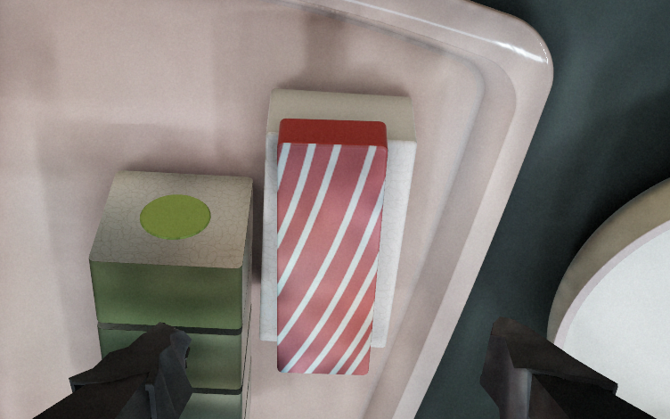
Please give distance of the point at x=273, y=130 from the green sushi slice at x=198, y=250. (in centimetres) Leave out the unit. 3.6
how far away is the point at x=225, y=61 from the point at x=3, y=245
(in centimetres) Leave out the unit. 9.4
How far does the camera sit from the green sushi slice at x=198, y=250 (centimetres)? Leave out the unit. 23.3
Can you tell how far the point at x=225, y=61 is from the camera (centimetres)? Leave out the unit. 23.5
I'd like the distance from the camera to the point at x=3, y=245. (in centimetres) Leave out the unit. 27.5
how far away is the point at x=340, y=45 from the camera in this shot
(in centimetres) Leave out the unit. 23.2
